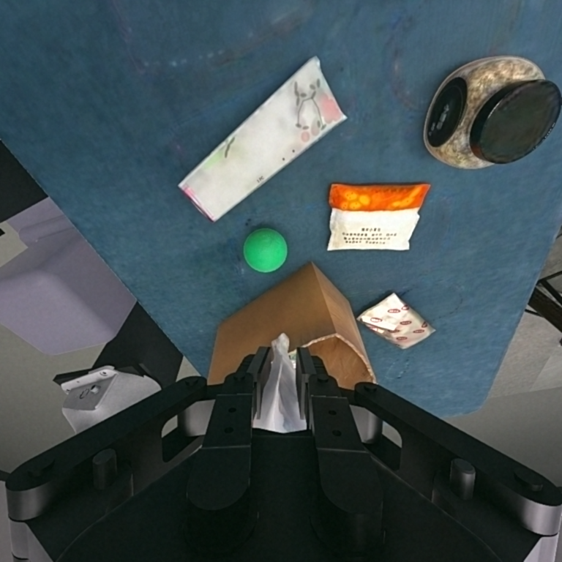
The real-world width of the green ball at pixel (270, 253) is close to 6 cm.
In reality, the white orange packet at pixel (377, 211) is 13 cm wide.
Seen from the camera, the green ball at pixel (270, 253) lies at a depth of 35 cm.
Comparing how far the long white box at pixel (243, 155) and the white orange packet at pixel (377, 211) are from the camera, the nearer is the long white box.
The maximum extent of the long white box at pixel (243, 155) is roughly 19 cm.
